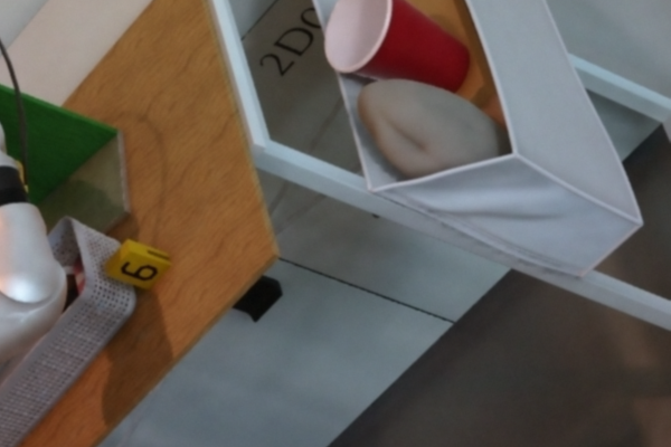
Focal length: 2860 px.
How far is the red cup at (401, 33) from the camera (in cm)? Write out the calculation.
Physical size ≈ 13.4 cm
Edge pixels: (330, 18), (467, 47)
Size in pixels = √((467 − 330)² + (47 − 18)²) = 140 px
Depth = focal length × physical size / size in pixels = 2860 × 13.4 / 140 = 273.7 cm
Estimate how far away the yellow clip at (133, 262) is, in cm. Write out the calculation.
Physical size ≈ 4.9 cm
Edge pixels: (111, 255), (163, 273)
Size in pixels = √((163 − 111)² + (273 − 255)²) = 55 px
Depth = focal length × physical size / size in pixels = 2860 × 4.9 / 55 = 254.8 cm
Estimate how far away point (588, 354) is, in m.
3.213
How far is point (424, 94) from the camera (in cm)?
259.8
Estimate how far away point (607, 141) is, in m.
2.756
